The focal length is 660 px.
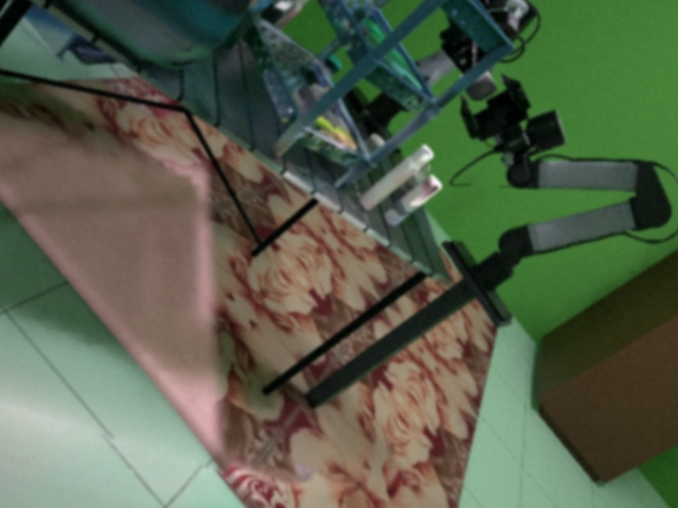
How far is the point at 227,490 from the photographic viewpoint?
49.61 inches

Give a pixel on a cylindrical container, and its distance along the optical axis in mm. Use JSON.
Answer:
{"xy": [432, 184], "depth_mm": 1176}

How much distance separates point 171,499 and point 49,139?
31.96 inches

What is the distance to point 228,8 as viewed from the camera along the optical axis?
0.849 meters

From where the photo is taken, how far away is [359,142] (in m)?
1.135

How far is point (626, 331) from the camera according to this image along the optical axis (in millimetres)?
2695

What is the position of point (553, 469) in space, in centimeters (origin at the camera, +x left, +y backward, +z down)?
(-82.3, -253.3, 82.8)

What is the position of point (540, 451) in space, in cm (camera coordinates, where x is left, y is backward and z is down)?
(-77.6, -254.4, 76.3)

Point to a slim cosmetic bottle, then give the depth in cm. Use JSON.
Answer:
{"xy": [364, 199], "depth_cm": 117.0}

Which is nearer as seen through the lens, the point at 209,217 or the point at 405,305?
the point at 209,217

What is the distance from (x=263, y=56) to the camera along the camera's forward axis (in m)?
1.082

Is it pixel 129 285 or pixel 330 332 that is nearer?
pixel 129 285

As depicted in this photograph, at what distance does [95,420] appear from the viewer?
44.82 inches

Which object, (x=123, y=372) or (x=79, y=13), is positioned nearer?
(x=79, y=13)

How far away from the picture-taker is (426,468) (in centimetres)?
180.0

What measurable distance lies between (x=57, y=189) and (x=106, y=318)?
30.6 centimetres

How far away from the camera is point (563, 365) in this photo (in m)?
2.868

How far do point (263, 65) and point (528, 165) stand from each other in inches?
21.82

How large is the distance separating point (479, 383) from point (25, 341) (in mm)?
1718
